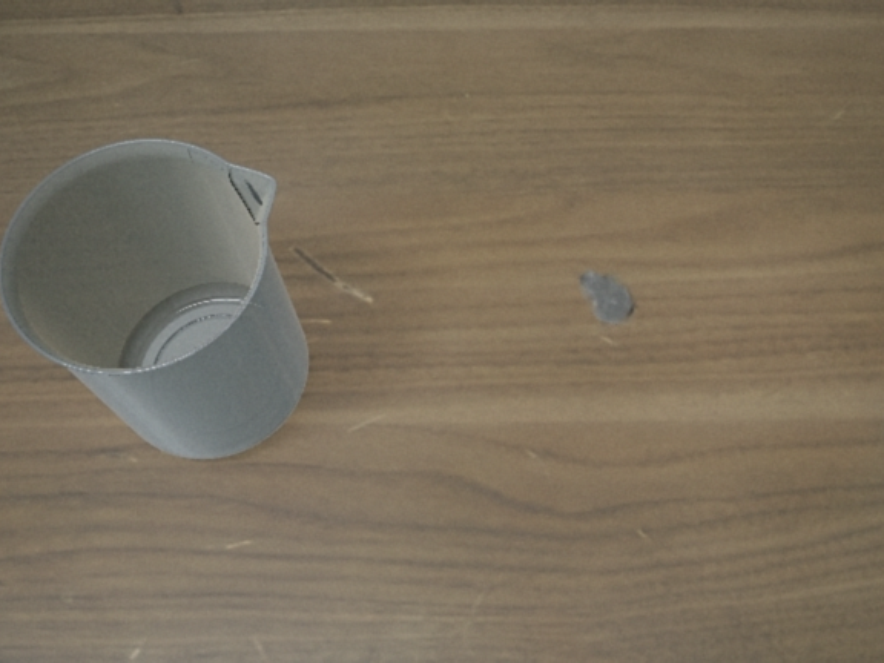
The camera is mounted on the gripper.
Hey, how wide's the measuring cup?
around 76 mm

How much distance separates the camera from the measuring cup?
around 401 mm

